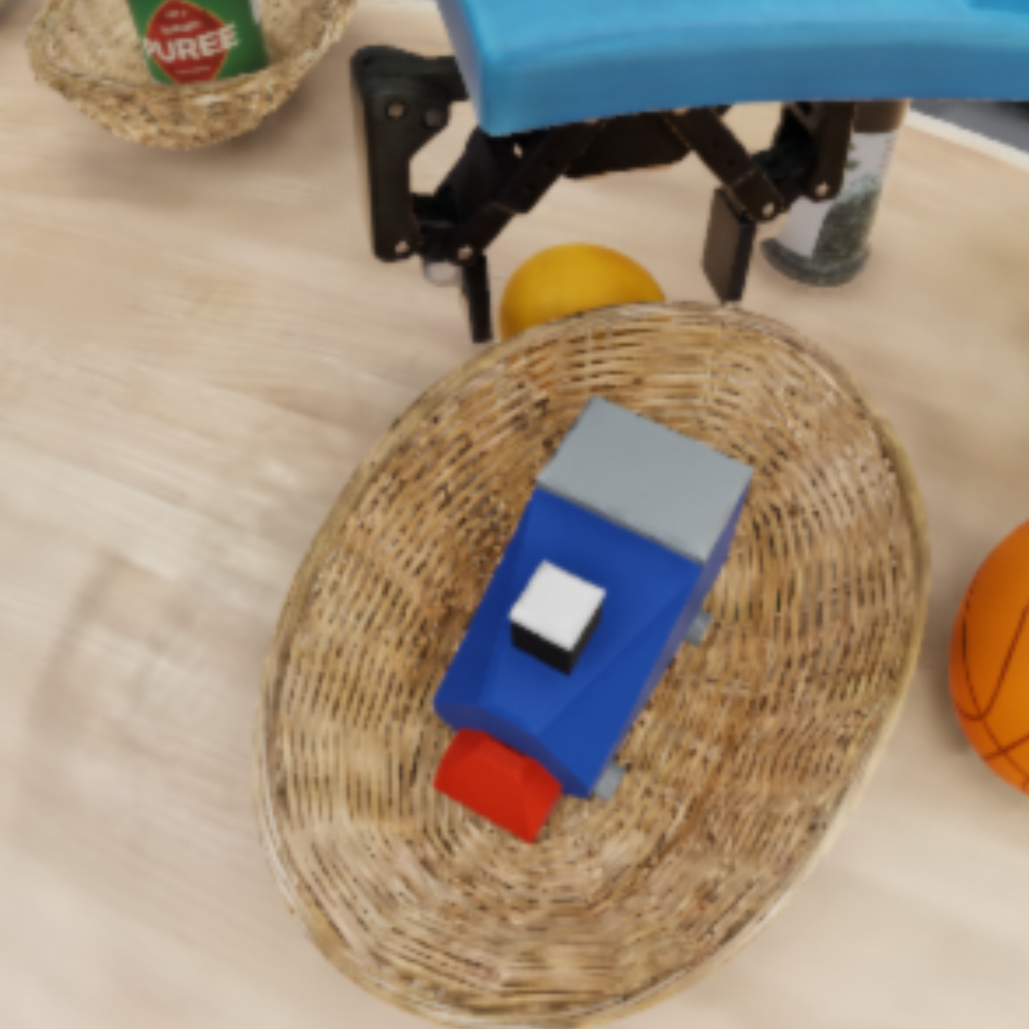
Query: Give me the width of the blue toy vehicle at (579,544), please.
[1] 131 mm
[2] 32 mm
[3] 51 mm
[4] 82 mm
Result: 3
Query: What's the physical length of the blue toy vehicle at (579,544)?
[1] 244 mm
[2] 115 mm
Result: 2
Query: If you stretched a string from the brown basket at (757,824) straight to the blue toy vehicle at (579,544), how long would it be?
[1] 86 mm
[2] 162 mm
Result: 1
